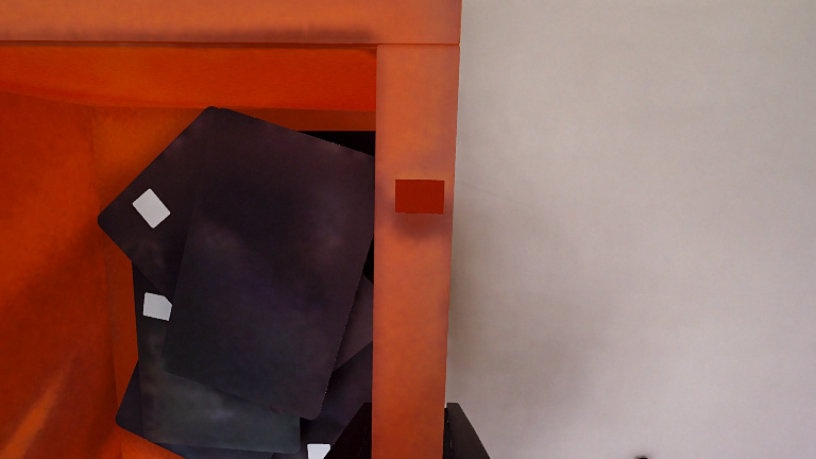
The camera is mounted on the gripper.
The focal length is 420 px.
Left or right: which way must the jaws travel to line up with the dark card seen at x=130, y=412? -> left
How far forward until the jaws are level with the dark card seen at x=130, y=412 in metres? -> 0.036
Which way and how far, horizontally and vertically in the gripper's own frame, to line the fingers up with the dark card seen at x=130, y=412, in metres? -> left: 0.097; down: 0.037
